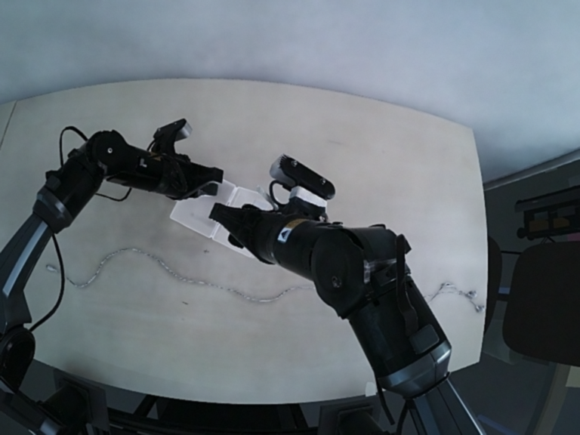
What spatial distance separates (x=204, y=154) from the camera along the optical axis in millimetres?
483

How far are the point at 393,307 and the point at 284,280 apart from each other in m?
0.34

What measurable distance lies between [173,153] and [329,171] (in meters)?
0.30

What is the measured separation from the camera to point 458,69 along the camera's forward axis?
406mm

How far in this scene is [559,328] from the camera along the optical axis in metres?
0.50

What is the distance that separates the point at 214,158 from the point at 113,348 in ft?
1.45

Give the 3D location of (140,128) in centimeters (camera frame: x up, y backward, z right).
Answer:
(18.9, -46.8, -31.7)

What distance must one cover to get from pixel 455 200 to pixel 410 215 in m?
0.16

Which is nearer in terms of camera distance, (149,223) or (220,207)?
(220,207)

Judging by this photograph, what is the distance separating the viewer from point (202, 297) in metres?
0.44

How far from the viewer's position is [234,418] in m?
0.67

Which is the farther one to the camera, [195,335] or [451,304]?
[451,304]

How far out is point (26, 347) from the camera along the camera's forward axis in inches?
5.58

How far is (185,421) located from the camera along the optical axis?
0.60 metres

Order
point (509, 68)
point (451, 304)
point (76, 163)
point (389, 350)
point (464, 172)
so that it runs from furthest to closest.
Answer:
point (464, 172), point (451, 304), point (509, 68), point (76, 163), point (389, 350)

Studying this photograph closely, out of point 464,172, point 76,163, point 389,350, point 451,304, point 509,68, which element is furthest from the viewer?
point 464,172

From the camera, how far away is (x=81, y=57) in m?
0.36

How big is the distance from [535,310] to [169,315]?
1.21 meters

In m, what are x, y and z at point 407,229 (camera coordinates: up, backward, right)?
(-0.027, -0.530, 0.258)

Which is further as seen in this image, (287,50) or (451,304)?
(451,304)

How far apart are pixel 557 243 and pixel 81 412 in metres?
1.54

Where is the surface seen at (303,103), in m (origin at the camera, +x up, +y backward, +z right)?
(0.251, -0.535, 0.031)

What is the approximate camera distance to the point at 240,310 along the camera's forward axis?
451 mm
